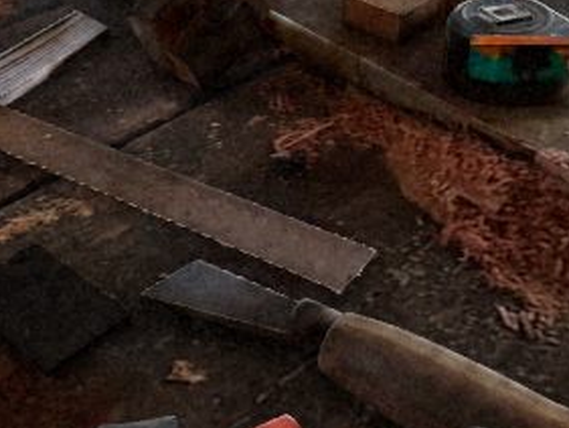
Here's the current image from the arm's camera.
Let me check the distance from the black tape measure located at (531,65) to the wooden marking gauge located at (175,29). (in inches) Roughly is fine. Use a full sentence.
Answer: The estimated distance from the wooden marking gauge located at (175,29) to the black tape measure located at (531,65) is 9 inches.
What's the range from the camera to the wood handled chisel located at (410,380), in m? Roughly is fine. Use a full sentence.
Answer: Relative to the camera, the wood handled chisel located at (410,380) sits at a depth of 0.35 meters.
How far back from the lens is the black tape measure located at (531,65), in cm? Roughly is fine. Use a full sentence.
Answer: The estimated depth of the black tape measure located at (531,65) from the camera is 51 centimeters.
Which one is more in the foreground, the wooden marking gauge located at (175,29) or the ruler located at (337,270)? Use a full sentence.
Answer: Of the wooden marking gauge located at (175,29) and the ruler located at (337,270), the camera is closer to the ruler.
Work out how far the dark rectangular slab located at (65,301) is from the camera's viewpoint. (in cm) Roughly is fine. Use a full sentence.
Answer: The distance from the camera to the dark rectangular slab located at (65,301) is 43 centimeters.
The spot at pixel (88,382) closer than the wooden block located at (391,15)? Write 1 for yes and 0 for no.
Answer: 1
